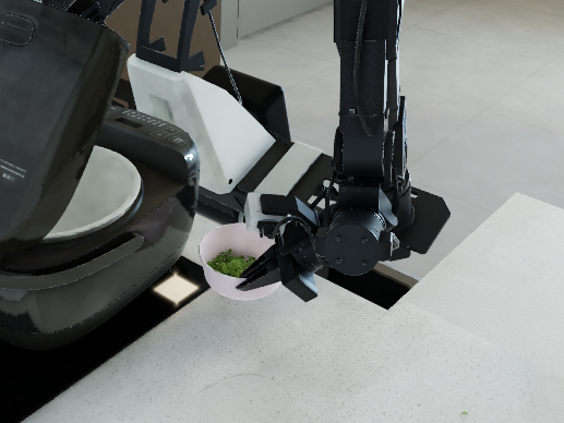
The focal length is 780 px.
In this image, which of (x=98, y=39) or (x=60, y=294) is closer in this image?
(x=98, y=39)

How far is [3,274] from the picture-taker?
85.9 cm

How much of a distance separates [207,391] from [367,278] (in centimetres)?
128.2

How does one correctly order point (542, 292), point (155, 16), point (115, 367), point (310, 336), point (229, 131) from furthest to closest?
point (155, 16)
point (229, 131)
point (542, 292)
point (310, 336)
point (115, 367)

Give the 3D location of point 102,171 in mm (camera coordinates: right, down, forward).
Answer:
(-247, -55, 1067)

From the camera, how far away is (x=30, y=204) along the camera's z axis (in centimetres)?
79.6

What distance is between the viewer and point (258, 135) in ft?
4.306

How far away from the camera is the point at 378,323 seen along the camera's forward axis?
41.69 inches

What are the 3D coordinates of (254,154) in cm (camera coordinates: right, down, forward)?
(-4.6, -9.7, 132.2)

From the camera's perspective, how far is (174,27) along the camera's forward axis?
2604 mm

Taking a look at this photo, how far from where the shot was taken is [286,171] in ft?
4.229

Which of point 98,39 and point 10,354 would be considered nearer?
point 98,39

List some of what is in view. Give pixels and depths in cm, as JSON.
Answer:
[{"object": "black rice cooker", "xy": [39, 84], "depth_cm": 81.0}]

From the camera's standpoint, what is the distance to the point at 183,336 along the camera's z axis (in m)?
1.011

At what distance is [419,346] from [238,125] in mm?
462

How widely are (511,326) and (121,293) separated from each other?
20.41 inches

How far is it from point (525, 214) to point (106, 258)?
73.5 centimetres

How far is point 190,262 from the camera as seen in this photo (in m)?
1.139
